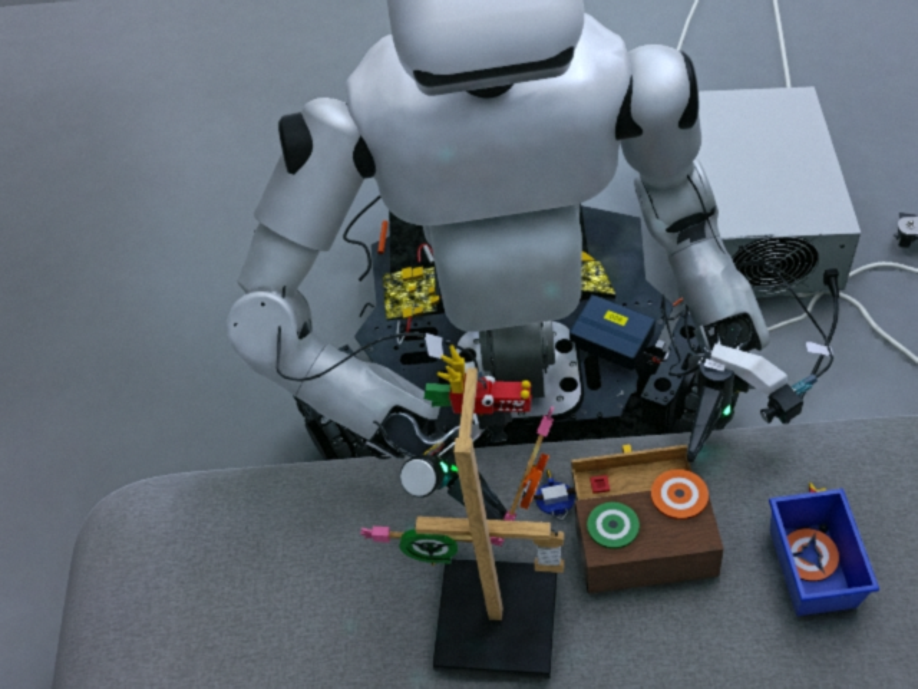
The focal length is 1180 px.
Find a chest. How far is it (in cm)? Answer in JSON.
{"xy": [644, 563], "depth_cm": 125.7}
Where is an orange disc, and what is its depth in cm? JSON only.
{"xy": [689, 495], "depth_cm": 129.2}
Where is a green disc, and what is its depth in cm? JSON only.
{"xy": [604, 528], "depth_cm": 127.5}
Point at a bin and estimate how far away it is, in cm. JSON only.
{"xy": [831, 504], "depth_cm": 129.9}
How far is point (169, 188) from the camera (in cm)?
223.2
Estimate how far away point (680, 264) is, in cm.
137.9
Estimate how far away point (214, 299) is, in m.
2.069
